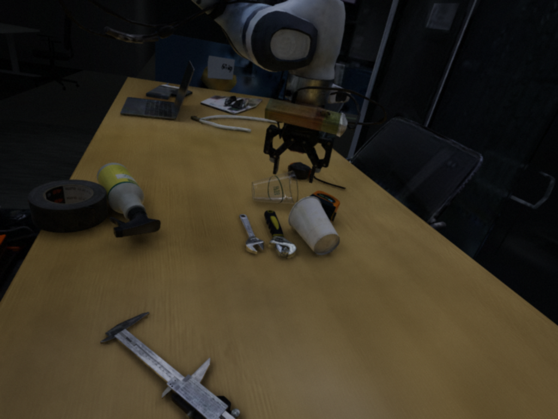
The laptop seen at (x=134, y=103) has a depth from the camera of one thousand four hundred forty-nine millimetres.
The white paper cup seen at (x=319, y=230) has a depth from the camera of six hundred fifty-two millimetres.
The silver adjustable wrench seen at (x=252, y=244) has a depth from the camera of six hundred forty-nine millimetres.
